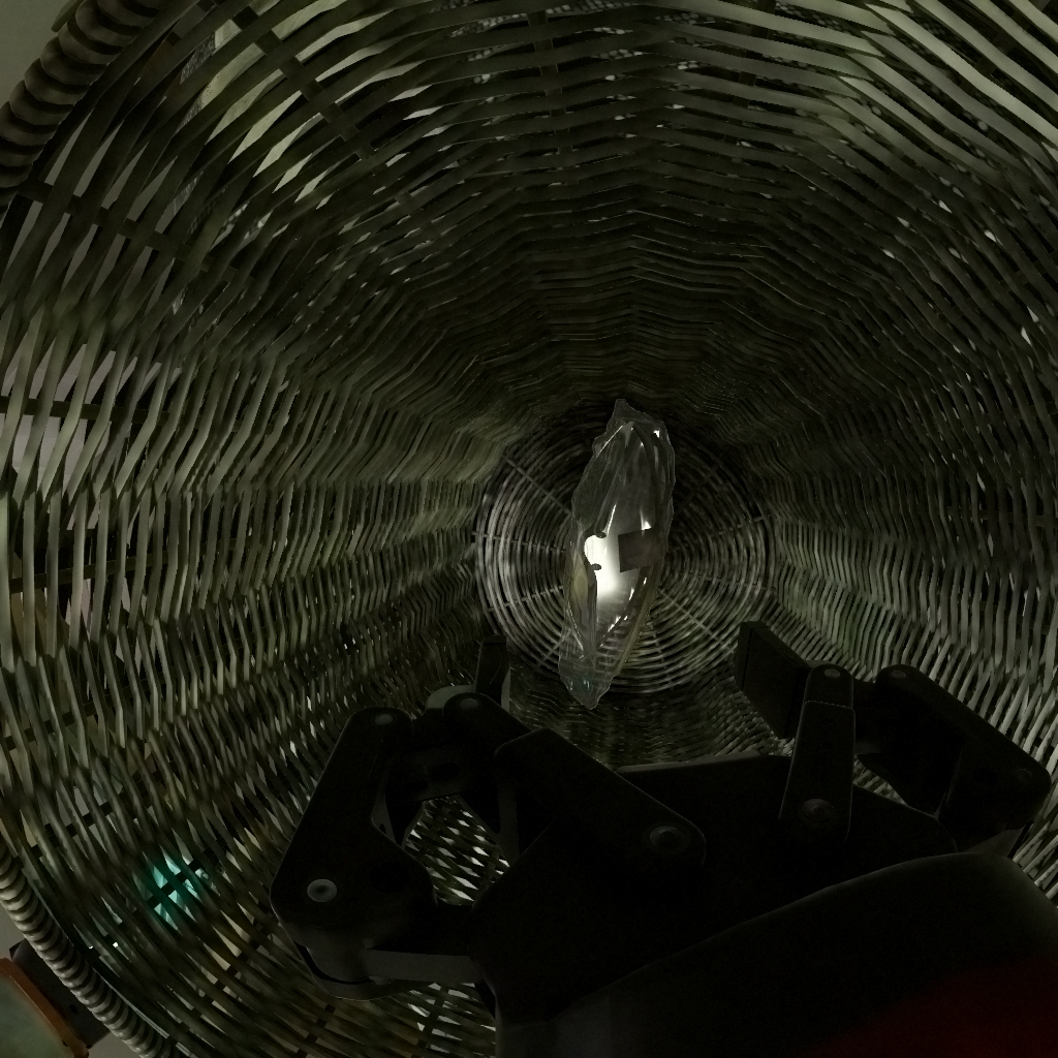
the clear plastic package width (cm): 5.5
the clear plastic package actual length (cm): 15.9
